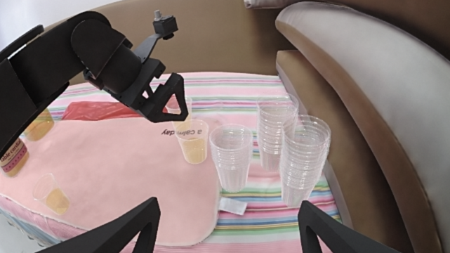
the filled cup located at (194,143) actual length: 4in
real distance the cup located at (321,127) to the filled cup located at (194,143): 9in
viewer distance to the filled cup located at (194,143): 14in
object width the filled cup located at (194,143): 2in
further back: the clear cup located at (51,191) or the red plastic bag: the red plastic bag
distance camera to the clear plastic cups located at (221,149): 11in
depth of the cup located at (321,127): 10in
